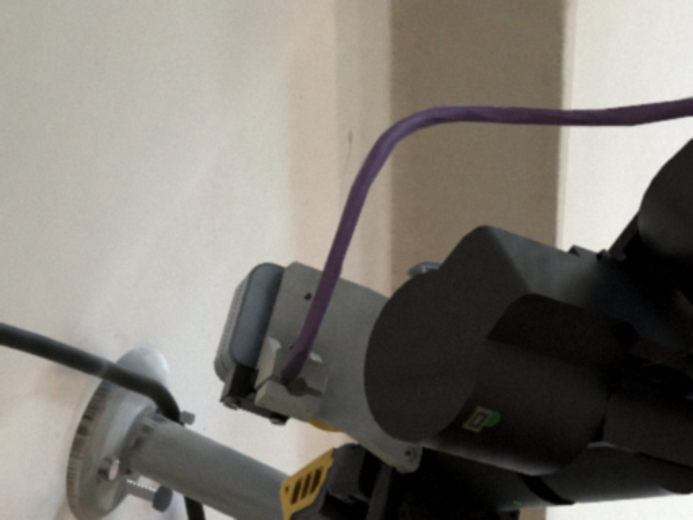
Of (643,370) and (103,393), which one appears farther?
(103,393)

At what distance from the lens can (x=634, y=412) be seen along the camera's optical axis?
831 mm

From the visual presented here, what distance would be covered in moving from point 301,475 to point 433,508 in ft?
0.23

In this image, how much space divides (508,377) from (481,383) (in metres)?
0.01

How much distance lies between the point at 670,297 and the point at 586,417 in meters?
0.06

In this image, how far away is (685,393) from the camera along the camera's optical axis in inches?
33.34

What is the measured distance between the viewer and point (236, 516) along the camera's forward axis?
1020mm

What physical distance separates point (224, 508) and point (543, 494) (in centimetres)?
18.0

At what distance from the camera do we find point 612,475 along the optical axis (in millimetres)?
849

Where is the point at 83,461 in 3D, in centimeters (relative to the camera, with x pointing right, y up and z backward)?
(-10.5, -8.0, -100.5)

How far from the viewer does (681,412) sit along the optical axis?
84.1 centimetres

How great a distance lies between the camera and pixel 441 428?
794mm

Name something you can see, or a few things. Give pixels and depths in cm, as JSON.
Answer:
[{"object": "silver bolt", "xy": [108, 469], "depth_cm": 101.2}, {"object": "black cable", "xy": [110, 373], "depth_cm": 98.0}]

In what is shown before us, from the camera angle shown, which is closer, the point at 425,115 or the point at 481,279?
the point at 481,279

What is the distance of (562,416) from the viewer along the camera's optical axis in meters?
0.81

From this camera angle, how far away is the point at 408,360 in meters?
0.81

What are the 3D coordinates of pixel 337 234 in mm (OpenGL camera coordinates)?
(-3, 8, -839)

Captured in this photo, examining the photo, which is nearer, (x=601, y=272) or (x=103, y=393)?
(x=601, y=272)
